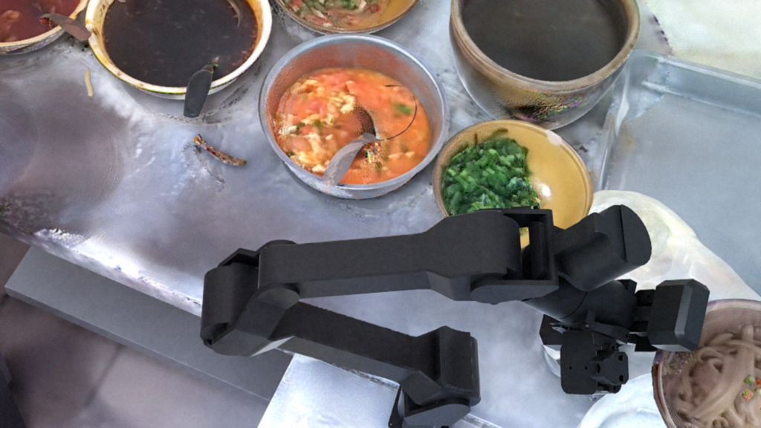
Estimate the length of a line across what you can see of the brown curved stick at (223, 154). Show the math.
Actual size ≈ 6.8 cm
Opposite edges: (194, 138), (240, 164)
Size in the image = √((240 − 194)² + (164 − 138)²) = 53 px
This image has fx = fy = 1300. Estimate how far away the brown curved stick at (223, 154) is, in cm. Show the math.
Distance = focal length × actual size ÷ size in the image = 1300 × 6.8 ÷ 53 = 166.8 cm
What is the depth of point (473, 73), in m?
1.564
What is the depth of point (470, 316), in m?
1.522
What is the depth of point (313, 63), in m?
1.642
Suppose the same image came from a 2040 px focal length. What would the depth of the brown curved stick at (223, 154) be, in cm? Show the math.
Distance = focal length × actual size ÷ size in the image = 2040 × 6.8 ÷ 53 = 261.7 cm
